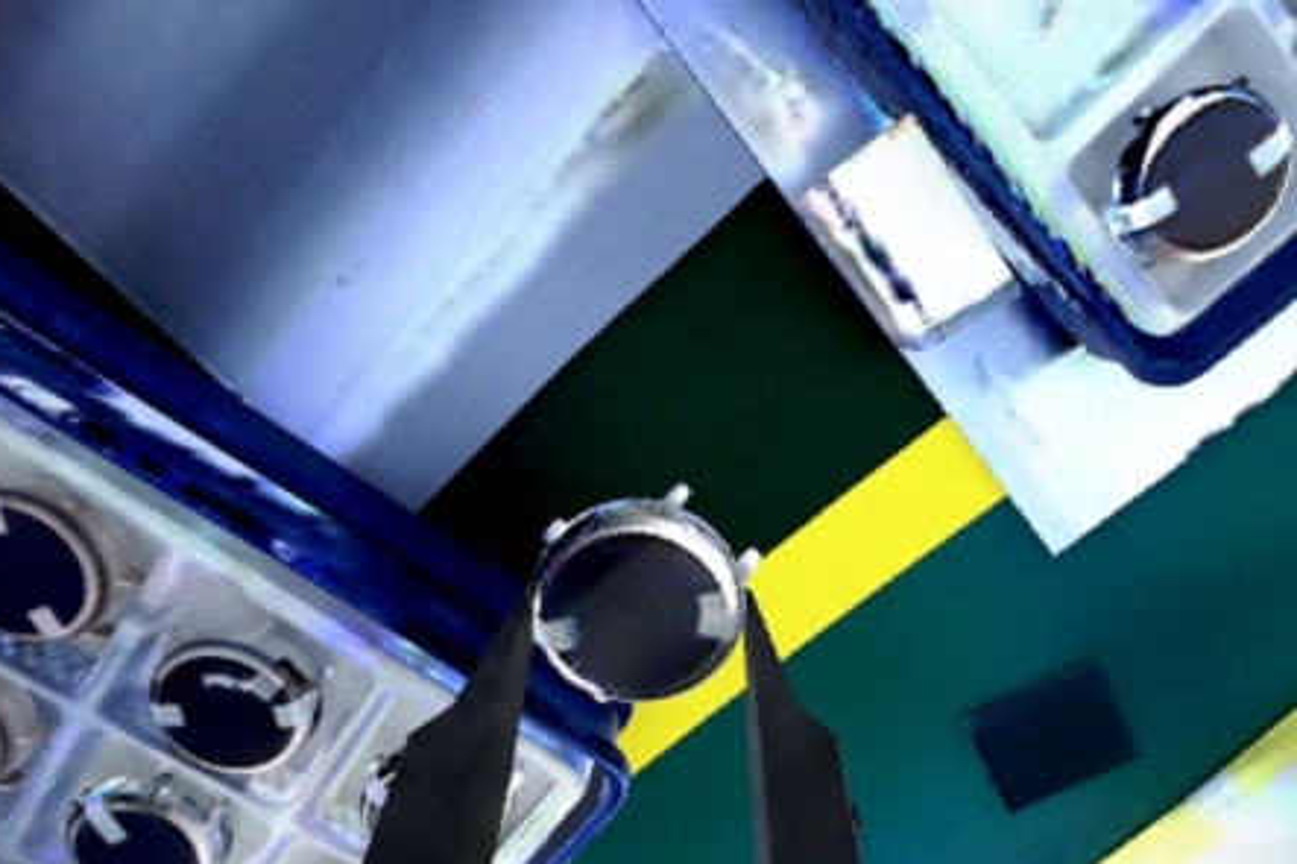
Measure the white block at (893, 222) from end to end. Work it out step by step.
Physical size ~ 5.8 cm
Opposite edges: (852, 155), (961, 330)
Apparent size = sqrt((961 - 852)**2 + (330 - 155)**2) = 206 px
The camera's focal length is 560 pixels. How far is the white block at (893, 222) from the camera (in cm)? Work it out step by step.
Depth = focal length * physical size / apparent size = 560 * 5.8 / 206 = 15.8 cm
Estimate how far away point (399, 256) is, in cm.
17.9
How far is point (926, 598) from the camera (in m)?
0.211
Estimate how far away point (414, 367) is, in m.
0.187
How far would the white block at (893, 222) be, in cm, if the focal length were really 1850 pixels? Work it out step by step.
Depth = focal length * physical size / apparent size = 1850 * 5.8 / 206 = 52.1 cm
